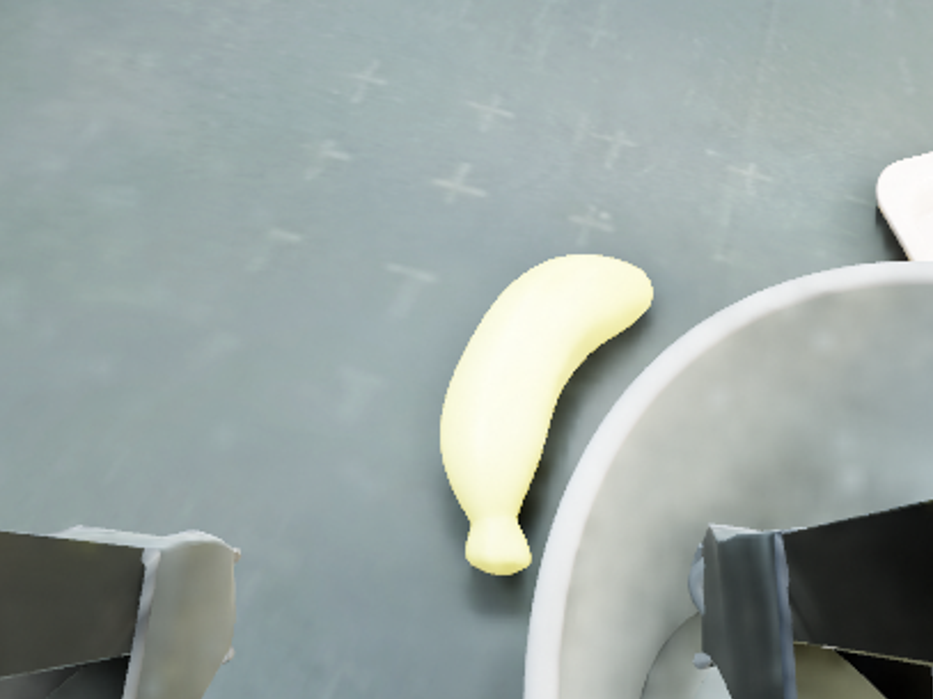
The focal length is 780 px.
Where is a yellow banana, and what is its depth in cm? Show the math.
Pixel: (510, 367)
Edges: (468, 517), (591, 254)
Size in the image = sqrt((591 - 468)**2 + (517 - 254)**2) = 290 px
Actual size ~ 7.8 cm
Distance = focal length * actual size / size in the image = 780 * 7.8 / 290 = 21.0 cm
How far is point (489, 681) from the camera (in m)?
0.185
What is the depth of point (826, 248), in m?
0.259
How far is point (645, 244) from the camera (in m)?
0.260
